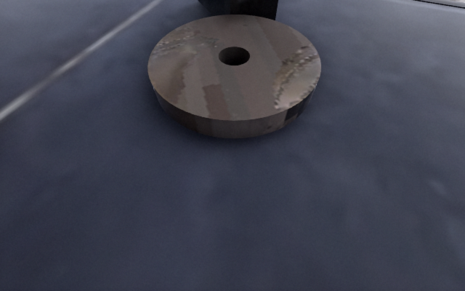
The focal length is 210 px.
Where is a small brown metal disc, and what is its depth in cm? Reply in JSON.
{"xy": [262, 77], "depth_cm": 7.4}
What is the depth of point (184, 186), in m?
0.06
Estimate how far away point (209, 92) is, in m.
0.07
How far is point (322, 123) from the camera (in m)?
0.07
